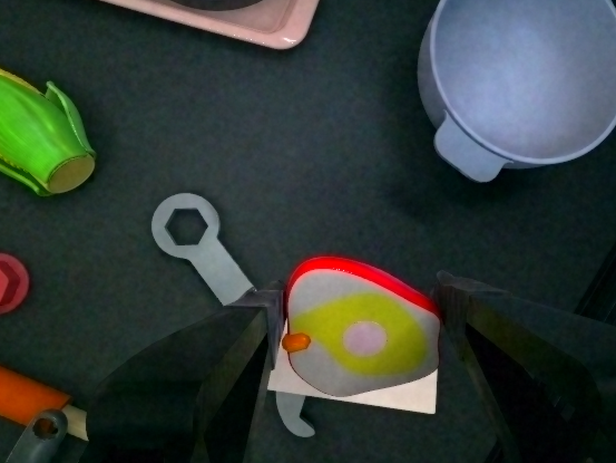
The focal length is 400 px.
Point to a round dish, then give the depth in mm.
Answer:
(526, 31), 259 mm

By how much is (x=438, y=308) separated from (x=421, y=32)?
0.208 m

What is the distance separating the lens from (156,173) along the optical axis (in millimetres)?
245

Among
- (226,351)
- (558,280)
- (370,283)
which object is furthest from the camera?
(558,280)

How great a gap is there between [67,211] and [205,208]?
8.0 cm

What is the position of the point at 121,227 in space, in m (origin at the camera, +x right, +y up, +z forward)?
(-0.110, 0.003, 0.241)

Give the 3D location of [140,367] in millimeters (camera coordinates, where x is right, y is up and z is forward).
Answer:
(-33, -27, 81)

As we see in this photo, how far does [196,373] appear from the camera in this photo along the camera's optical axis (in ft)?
0.254

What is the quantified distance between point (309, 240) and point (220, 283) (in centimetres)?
6.0

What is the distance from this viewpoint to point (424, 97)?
0.750 feet

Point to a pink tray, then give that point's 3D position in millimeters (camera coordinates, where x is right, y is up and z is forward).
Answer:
(279, 15), at (-18, 138, 256)

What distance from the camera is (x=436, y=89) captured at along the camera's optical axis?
212mm

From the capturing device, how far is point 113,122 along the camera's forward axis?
244mm

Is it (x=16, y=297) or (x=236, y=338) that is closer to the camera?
(x=236, y=338)

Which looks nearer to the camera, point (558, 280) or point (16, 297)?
point (16, 297)

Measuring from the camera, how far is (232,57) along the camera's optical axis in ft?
0.833

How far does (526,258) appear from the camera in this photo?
0.873 feet

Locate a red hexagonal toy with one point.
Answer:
[9,270]

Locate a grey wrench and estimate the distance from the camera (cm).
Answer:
(204,252), 23.7 cm

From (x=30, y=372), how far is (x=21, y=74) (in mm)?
172

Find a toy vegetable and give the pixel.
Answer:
(17, 111)

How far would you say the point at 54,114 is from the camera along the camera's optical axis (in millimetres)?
207
